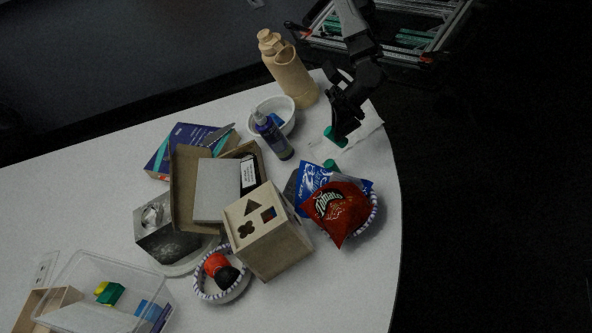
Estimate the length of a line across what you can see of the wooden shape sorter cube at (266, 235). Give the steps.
Real size: about 19.8 cm
Edge pixels: (242, 197), (288, 268)
Apparent size = sqrt((288 - 242)^2 + (268 - 197)^2) = 85 px
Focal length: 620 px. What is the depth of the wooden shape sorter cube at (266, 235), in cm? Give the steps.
Depth = focal length * real size / apparent size = 620 * 19.8 / 85 = 144.4 cm
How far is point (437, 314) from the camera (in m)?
2.057
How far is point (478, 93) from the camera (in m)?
2.378
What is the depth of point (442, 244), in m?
2.228
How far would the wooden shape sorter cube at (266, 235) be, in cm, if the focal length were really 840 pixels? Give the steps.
Depth = focal length * real size / apparent size = 840 * 19.8 / 85 = 195.7 cm
